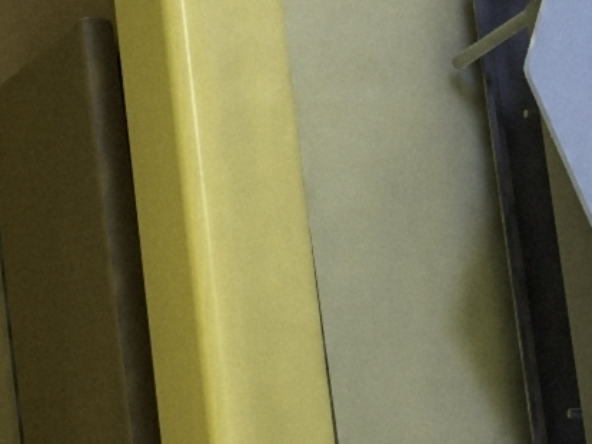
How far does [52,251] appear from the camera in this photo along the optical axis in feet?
5.72

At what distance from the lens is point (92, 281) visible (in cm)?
170.6

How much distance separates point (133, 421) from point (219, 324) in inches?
3.76

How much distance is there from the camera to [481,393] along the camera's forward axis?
5.437ft

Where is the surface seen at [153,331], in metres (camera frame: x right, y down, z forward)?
(-0.058, 0.045, 1.637)

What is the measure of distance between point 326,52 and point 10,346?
0.23 meters

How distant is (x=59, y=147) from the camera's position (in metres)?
1.74

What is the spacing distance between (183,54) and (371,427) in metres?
0.17

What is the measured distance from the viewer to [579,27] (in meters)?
1.56

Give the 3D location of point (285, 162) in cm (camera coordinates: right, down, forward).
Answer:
(-0.4, -2.4, 164.1)

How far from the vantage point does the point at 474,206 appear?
66.22 inches

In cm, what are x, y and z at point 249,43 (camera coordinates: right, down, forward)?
(-1.9, -7.3, 164.8)

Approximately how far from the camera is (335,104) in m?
1.67

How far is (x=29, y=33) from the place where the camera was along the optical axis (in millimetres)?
1829

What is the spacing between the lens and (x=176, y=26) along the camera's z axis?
5.349 feet
